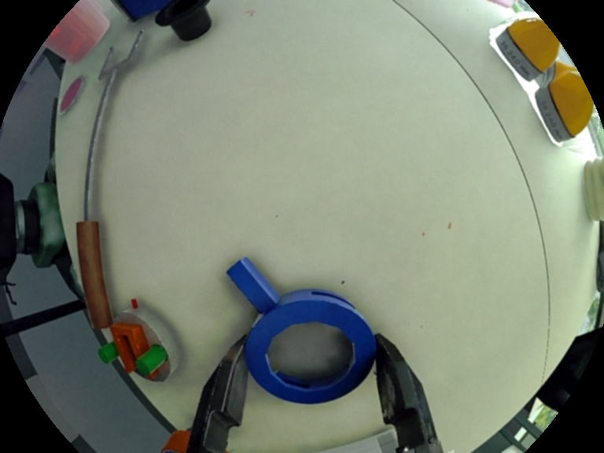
Say which is more distant from the camera: the plug @ (148, 366) or the black container @ (193, 27). Answer: black container
I want to know how far the blue collar @ (264, 300) is from the camera. Give it in mm. Answer: 107
If I drew a straight line from the blue collar @ (264, 300) to the black container @ (193, 27), how long would it be in mm? Answer: 209
Where along the depth axis is the fork @ (89, 254), counting from the camera in mm? Answer: 104
How far off is the grey disc @ (139, 323) from whoever took this picture in mm? Answer: 104
whats closer to the camera the point at (391, 385) or the point at (401, 182) Answer: point at (391, 385)
camera to the point at (443, 382) distance pls
Give it in mm. Answer: 118
